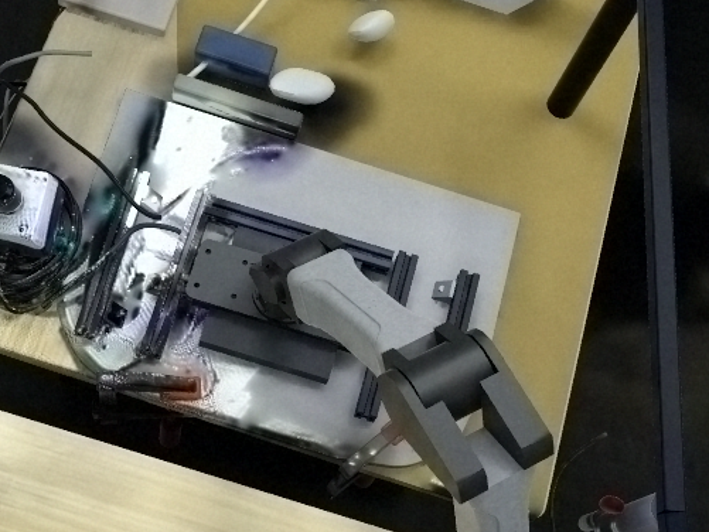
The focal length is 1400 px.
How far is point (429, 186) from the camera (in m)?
1.590
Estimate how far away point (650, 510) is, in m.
1.183
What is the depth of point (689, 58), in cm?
277.3
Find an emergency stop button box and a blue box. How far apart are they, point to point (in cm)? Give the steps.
Emergency stop button box: pixel (23, 207), depth ≈ 140.5 cm
Blue box: pixel (256, 71), depth ≈ 157.9 cm
Difference in the image plane ≈ 26.8 cm
Depth difference = 157.9 - 140.5 = 17.4 cm
Straight-line distance = √(difference in the image plane² + depth difference²) = √(26.8² + 17.4²) = 32.0 cm
